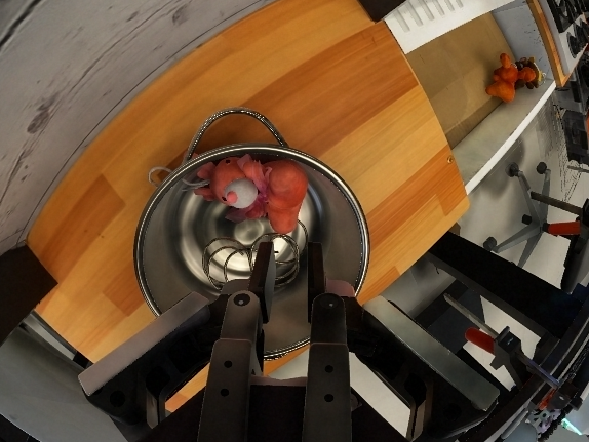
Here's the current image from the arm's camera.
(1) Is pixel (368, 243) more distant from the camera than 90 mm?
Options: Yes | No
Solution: Yes
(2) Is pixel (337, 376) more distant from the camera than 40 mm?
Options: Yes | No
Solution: Yes
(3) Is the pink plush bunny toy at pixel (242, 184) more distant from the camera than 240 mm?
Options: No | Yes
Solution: No
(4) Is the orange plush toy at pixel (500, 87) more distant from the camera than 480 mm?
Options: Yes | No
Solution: No
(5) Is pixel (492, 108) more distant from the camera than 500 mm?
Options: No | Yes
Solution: No
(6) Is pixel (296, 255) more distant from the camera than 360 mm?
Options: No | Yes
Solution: No
